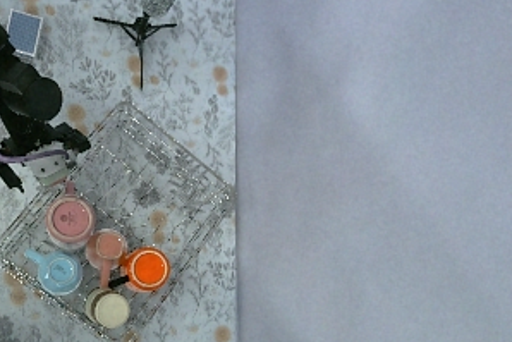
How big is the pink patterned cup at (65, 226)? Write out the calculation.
True size ≈ 9.2 cm
Endpoints: (55, 243), (83, 200)
Apparent size = √((83 - 55)² + (243 - 200)²) = 51 px
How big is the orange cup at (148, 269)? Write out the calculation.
True size ≈ 9.8 cm
Endpoints: (120, 269), (169, 269)
Apparent size = 169 - 120 = 49 px
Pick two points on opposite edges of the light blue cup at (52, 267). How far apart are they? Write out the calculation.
True size ≈ 7.6 cm
Endpoints: (51, 293), (53, 251)
Apparent size = √((53 - 51)² + (293 - 251)²) = 42 px
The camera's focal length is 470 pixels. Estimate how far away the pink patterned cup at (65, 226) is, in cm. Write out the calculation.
Depth = focal length · true size / apparent size = 470 · 9.2 / 51 = 84.8 cm
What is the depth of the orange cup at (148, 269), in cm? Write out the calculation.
Depth = focal length · true size / apparent size = 470 · 9.8 / 49 = 94.0 cm
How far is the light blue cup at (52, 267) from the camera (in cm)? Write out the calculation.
Depth = focal length · true size / apparent size = 470 · 7.6 / 42 = 85.0 cm
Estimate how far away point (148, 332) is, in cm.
100.0
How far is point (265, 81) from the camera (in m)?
0.972
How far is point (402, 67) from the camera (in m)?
0.579
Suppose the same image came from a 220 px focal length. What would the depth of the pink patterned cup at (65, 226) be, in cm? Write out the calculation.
Depth = focal length · true size / apparent size = 220 · 9.2 / 51 = 39.7 cm
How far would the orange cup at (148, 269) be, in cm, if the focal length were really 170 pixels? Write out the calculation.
Depth = focal length · true size / apparent size = 170 · 9.8 / 49 = 34.0 cm
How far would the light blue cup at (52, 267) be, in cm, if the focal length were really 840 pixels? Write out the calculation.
Depth = focal length · true size / apparent size = 840 · 7.6 / 42 = 152.0 cm
